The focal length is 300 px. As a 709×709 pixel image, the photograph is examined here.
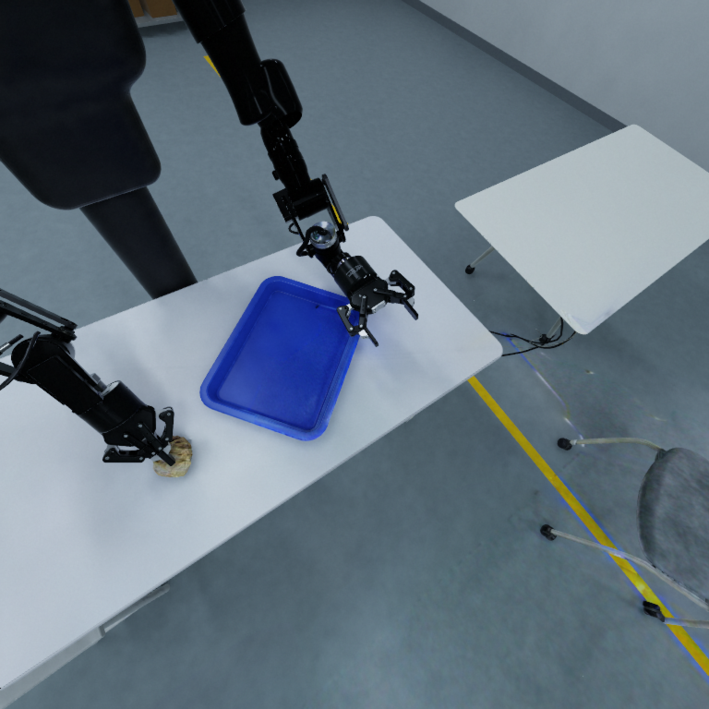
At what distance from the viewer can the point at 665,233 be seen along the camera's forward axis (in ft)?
3.61

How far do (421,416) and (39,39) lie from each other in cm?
149.5

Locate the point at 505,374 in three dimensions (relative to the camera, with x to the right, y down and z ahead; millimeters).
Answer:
(815, 107, 1640)

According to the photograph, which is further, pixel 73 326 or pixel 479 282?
pixel 479 282

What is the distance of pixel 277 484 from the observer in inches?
24.52

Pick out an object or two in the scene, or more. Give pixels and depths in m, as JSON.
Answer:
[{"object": "chair", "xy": [680, 530], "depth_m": 1.008}, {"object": "blue tray", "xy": [267, 354], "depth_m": 0.742}]

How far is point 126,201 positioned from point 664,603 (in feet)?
7.40

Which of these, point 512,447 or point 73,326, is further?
point 512,447

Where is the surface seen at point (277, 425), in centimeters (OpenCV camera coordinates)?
(-16.3, 14.9, 64.2)

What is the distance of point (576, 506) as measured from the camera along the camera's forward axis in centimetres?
138.0

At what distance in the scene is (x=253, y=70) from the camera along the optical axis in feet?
1.61

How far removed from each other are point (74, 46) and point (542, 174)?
4.534 feet

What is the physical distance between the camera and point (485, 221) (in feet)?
3.39

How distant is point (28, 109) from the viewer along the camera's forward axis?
15.77 inches

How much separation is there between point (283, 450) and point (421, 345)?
42.6 cm

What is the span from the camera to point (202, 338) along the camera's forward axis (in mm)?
747

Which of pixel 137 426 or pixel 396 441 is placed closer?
pixel 137 426

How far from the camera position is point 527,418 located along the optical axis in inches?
60.69
